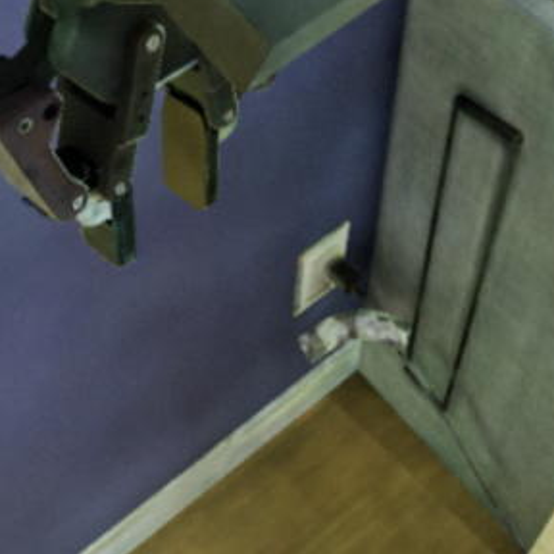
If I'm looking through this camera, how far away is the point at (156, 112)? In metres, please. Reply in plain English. The camera is 1.17 meters from the point at (156, 112).
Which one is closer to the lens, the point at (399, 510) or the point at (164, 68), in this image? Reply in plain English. The point at (164, 68) is in front.
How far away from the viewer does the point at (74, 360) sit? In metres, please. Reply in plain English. The camera is 1.35 meters from the point at (74, 360).
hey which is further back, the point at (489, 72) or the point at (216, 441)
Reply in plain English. Probably the point at (216, 441).
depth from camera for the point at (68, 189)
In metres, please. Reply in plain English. The point at (68, 189) sits about 0.45 meters away.
